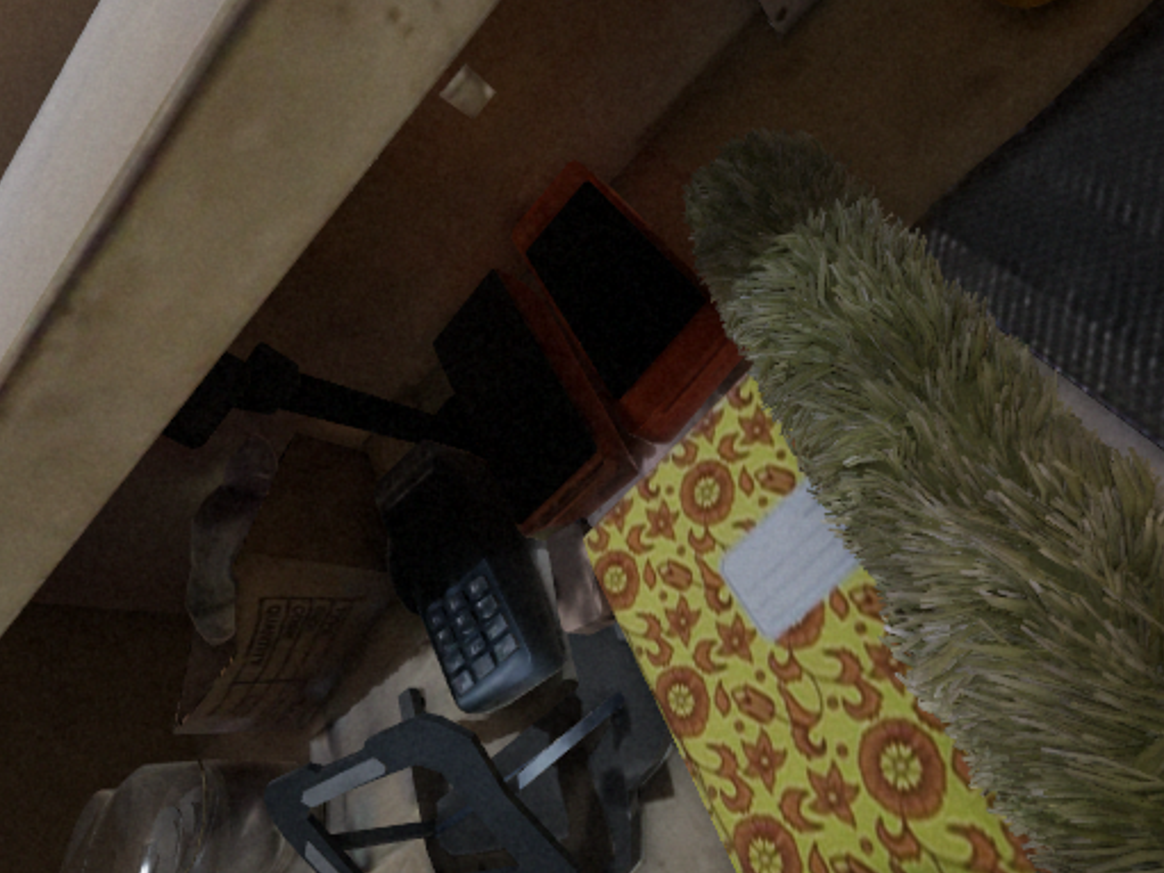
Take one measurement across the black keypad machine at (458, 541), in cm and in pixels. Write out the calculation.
Actual size ≈ 17.3 cm
Edges: (419, 442), (519, 697)
Apparent size = sqrt((519 - 419)^2 + (697 - 442)^2) = 274 px
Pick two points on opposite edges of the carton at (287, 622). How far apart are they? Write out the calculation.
Actual size ≈ 23.4 cm
Edges: (278, 729), (304, 435)
Apparent size = sqrt((304 - 278)^2 + (729 - 435)^2) = 295 px
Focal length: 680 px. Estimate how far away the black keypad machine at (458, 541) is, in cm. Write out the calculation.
Depth = focal length * actual size / apparent size = 680 * 17.3 / 274 = 42.9 cm
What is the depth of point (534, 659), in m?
0.389
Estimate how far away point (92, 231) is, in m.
0.149
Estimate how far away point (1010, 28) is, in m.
0.359
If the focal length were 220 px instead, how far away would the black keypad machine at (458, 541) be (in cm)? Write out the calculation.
Depth = focal length * actual size / apparent size = 220 * 17.3 / 274 = 13.9 cm
